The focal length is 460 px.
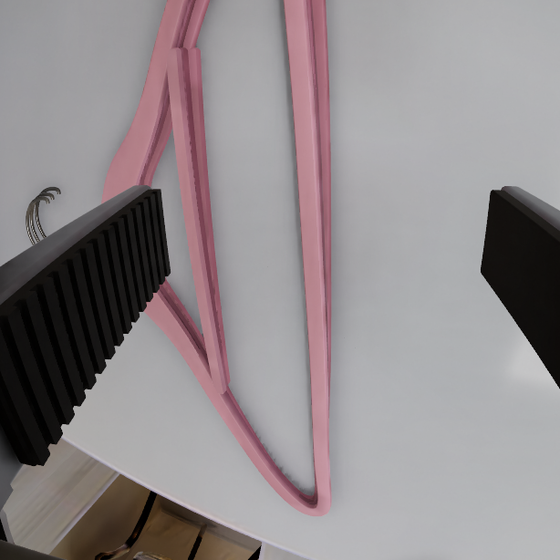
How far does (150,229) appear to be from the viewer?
3.65 inches

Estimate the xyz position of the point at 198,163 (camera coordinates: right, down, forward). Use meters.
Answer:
(-0.042, -0.060, 0.229)

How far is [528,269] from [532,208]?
0.043 ft

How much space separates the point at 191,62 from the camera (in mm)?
208

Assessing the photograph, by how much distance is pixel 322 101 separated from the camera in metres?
0.193

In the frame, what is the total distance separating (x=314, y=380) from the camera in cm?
24.6

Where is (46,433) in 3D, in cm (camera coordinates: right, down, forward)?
(-3.2, 2.1, 5.4)

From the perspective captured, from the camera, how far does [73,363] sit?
0.062 m

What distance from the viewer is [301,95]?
0.609ft

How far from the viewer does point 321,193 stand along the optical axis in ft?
0.681

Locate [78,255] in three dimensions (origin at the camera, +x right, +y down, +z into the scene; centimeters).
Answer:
(-3.0, -0.3, 6.3)

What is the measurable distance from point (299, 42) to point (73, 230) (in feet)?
0.479

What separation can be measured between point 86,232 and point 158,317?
20.7cm

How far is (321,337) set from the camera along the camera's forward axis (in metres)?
0.232

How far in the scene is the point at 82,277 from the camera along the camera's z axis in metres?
0.065
